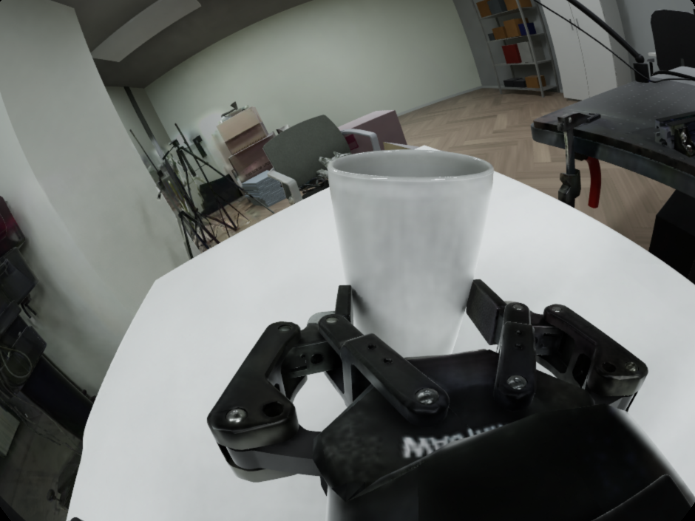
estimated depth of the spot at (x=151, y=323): 49.5 cm
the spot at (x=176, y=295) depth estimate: 54.8 cm
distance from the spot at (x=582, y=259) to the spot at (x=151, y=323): 69.1 cm
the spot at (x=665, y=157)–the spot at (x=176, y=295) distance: 82.9 cm
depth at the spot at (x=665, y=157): 17.6 cm
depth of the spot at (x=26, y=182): 68.5 cm
